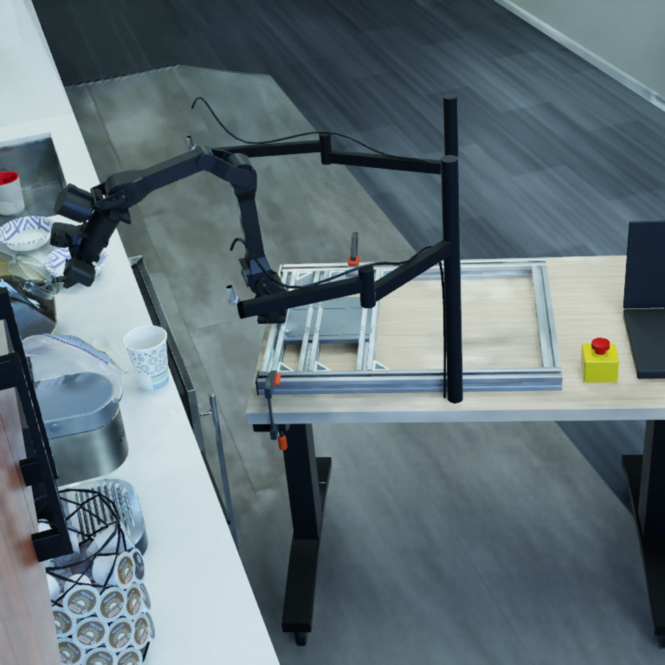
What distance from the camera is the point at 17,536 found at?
868 millimetres

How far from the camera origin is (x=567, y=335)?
2.56m

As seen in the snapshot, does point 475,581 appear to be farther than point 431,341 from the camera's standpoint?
Yes

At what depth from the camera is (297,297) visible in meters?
2.02

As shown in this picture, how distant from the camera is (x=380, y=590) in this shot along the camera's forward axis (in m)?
3.00

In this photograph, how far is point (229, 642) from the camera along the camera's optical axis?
5.845 feet

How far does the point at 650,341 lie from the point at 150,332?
3.463 feet

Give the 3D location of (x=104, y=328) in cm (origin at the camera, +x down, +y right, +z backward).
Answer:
(-0.9, -50.1, -255.4)

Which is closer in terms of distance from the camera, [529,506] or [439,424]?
[529,506]

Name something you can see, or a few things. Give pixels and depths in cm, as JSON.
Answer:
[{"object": "empty patterned paper bowl", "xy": [31, 230], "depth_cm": 295.4}, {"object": "paper cup", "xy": [146, 369], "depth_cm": 230.1}]

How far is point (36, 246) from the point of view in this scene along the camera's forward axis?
2.87 metres

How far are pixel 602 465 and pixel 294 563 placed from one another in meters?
0.99

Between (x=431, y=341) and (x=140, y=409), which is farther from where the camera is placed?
(x=431, y=341)

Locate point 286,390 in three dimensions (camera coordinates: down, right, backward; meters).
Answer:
(0.123, -0.098, -2.455)

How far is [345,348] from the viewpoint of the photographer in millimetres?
2588

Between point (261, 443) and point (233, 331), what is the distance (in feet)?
2.12

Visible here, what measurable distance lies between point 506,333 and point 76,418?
1.15 metres

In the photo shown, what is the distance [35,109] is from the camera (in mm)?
3647
